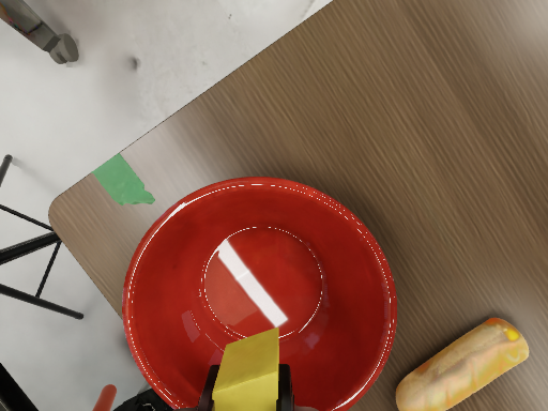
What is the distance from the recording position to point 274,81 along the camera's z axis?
0.240 metres

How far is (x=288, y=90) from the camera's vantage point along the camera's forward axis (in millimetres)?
240

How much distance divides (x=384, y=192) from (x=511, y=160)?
0.087 m

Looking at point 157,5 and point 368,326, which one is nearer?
point 368,326

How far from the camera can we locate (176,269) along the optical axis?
0.238m

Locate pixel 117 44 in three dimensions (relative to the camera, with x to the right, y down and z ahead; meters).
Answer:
(-0.380, -0.391, 0.875)

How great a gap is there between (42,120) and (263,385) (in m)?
0.996

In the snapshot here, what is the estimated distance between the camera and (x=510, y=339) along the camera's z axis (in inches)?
9.47

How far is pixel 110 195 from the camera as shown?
0.829 ft

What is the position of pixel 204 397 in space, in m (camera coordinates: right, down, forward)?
(-0.028, 0.078, 0.147)

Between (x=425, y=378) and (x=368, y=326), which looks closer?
(x=368, y=326)

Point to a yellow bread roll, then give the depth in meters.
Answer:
(473, 371), 0.243 meters

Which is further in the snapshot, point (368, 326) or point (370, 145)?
point (370, 145)

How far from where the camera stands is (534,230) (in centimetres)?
25.1

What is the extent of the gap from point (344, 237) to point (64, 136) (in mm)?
917

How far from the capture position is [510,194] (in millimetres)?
248

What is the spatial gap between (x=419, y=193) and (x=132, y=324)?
202 mm

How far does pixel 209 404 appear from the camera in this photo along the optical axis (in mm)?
143
